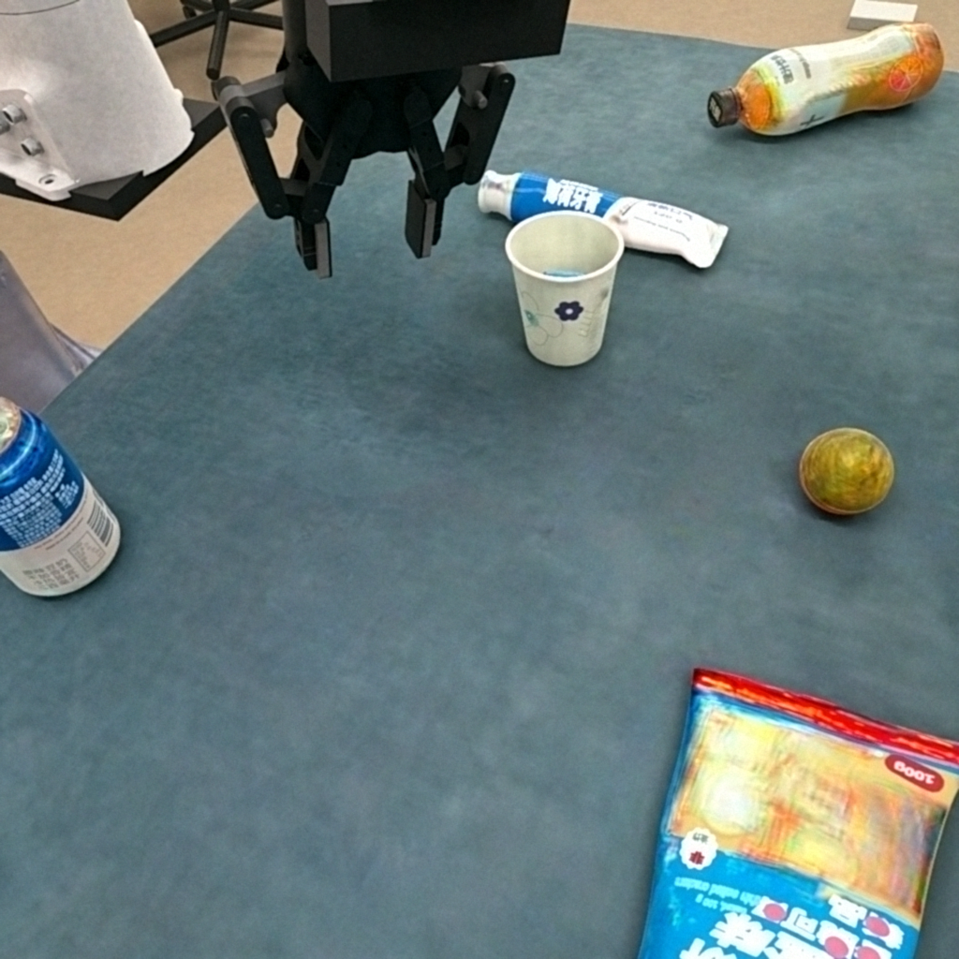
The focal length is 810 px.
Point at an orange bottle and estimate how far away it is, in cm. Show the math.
Location: (818, 86)
Edges: (739, 102), (943, 52)
Span in the image = sqrt((943 - 739)**2 + (102 - 52)**2) = 210 px
True span ~ 17.8 cm
Depth = focal length * true span / span in the image = 810 * 17.8 / 210 = 68.7 cm
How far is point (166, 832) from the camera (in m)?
0.39
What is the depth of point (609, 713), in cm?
41.2
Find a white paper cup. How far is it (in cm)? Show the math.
Location: (574, 304)
Edges: (538, 358), (572, 211)
Span in the image = sqrt((572 - 538)**2 + (358 - 211)**2) = 151 px
True span ~ 9.9 cm
Depth = focal length * true span / span in the image = 810 * 9.9 / 151 = 53.1 cm
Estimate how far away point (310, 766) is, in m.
0.41
